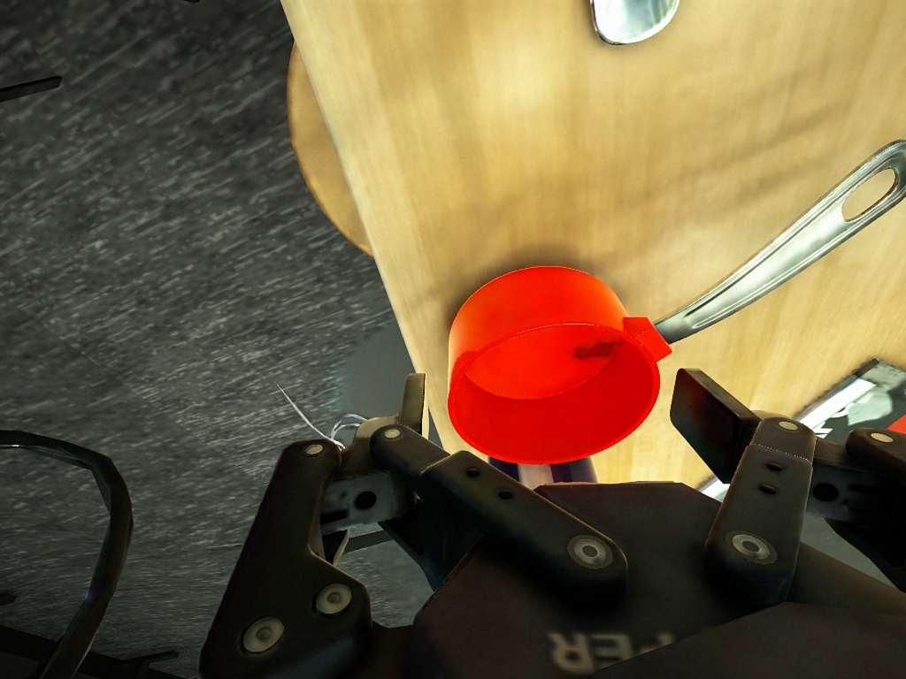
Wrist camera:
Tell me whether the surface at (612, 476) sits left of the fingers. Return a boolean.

false

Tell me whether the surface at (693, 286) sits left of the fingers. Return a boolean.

false

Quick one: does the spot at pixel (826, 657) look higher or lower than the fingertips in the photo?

lower

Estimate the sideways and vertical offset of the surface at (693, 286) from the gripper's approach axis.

right 56 mm, then up 35 mm

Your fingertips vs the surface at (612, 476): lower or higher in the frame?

higher

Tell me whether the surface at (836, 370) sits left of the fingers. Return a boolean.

false

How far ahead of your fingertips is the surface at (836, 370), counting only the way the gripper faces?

around 26 mm

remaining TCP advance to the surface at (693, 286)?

around 8 mm

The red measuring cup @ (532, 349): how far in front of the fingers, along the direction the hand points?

around 14 mm

